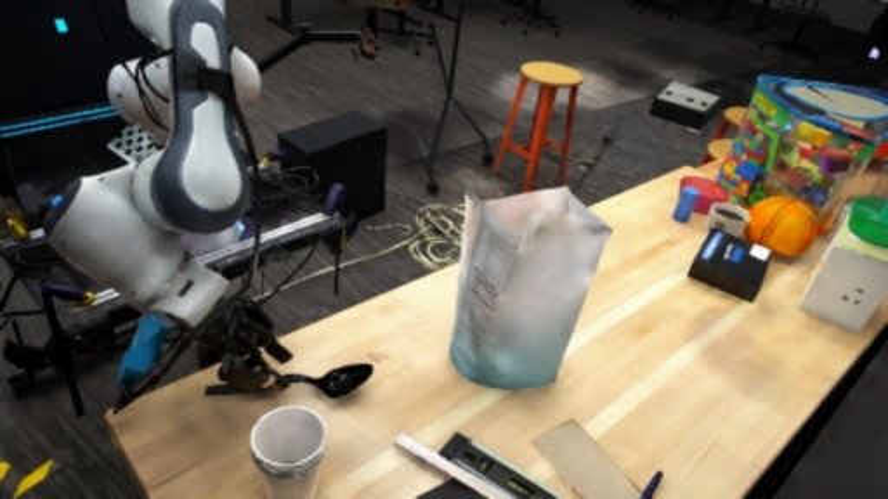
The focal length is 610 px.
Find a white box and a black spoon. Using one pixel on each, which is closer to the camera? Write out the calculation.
White box: at (842, 297), depth ~ 112.1 cm
Black spoon: at (349, 378), depth ~ 87.1 cm
Compare the depths: 87.1 < 112.1
Answer: black spoon
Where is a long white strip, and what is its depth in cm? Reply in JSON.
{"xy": [437, 463], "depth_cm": 76.5}
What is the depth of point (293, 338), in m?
0.938
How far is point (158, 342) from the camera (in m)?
0.732
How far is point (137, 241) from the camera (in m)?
0.663
